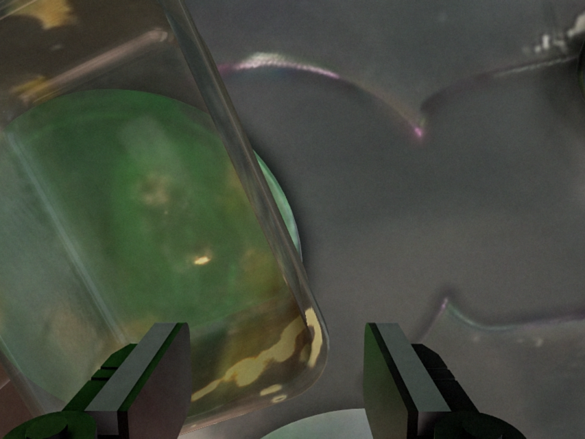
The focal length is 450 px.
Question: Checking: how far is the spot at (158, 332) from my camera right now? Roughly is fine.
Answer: 0.10 m

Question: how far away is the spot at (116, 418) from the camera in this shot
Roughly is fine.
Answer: 0.07 m

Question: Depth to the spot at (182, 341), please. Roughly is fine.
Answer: 0.10 m

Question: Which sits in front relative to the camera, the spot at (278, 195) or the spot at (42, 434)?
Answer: the spot at (42, 434)

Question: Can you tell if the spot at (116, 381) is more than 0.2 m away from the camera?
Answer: no

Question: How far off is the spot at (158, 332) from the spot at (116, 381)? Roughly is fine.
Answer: 0.02 m

